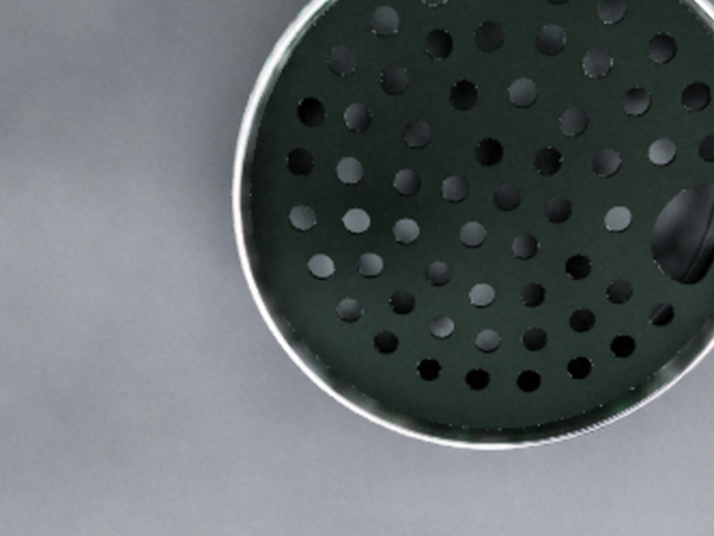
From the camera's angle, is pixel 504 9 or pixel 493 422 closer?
pixel 504 9

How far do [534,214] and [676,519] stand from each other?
0.100m

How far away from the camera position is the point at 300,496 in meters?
0.224

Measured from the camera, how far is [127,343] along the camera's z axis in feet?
0.697

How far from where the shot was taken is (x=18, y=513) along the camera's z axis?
0.231 m

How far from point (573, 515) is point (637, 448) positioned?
22 millimetres

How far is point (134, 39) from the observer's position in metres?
0.188

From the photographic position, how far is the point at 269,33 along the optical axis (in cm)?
18.5

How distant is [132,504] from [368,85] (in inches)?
4.89

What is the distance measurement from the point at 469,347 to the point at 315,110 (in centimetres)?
4.9

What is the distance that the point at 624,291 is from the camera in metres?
0.176

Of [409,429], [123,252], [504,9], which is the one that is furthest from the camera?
[123,252]

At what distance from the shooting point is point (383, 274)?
16.5 centimetres

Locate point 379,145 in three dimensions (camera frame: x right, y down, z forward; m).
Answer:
(0.004, -0.020, 0.157)

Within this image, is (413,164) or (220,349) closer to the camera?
(413,164)

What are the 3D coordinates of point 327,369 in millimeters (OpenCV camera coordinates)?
(-5, 18, 173)

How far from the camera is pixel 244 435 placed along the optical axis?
8.63 inches
